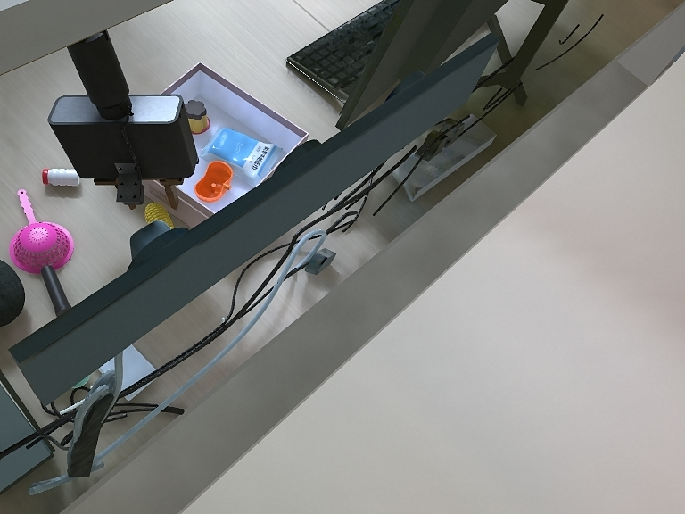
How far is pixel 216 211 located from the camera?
3.006 ft

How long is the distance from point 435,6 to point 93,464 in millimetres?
672

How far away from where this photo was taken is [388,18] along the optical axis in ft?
3.82

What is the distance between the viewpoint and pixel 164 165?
74.9 centimetres

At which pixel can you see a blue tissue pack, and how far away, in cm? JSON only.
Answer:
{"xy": [235, 149], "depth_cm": 94.2}

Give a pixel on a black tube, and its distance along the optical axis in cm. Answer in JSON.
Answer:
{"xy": [53, 285], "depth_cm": 79.8}

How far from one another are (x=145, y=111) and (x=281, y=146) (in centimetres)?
30.6

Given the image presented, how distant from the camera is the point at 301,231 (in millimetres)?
813

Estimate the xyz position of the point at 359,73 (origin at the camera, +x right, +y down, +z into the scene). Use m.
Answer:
(0.027, -0.303, 1.080)

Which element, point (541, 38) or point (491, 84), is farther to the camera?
point (491, 84)

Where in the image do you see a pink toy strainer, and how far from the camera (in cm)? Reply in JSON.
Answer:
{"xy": [28, 230], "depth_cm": 81.3}

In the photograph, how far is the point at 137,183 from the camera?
754 mm

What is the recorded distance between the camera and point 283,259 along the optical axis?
0.81 metres

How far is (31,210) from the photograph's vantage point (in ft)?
2.81

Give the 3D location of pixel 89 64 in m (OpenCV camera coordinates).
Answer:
(-0.249, -0.189, 0.642)

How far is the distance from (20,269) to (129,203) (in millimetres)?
180

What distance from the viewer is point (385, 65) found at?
839 millimetres

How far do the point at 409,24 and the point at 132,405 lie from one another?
1.823 ft
